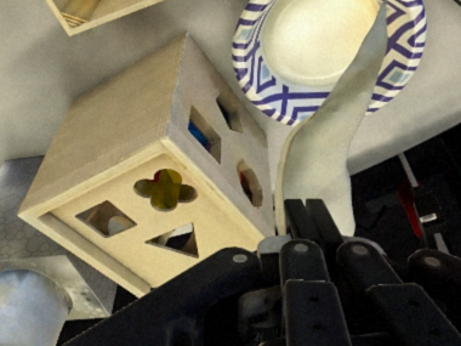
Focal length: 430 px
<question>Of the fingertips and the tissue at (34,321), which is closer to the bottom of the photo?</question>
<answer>the tissue at (34,321)</answer>
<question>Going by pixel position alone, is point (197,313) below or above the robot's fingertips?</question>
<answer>below</answer>
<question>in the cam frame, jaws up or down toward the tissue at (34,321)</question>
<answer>down</answer>
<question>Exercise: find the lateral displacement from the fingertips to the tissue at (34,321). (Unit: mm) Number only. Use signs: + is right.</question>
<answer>-185</answer>
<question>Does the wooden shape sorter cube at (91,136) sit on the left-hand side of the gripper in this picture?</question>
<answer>yes</answer>
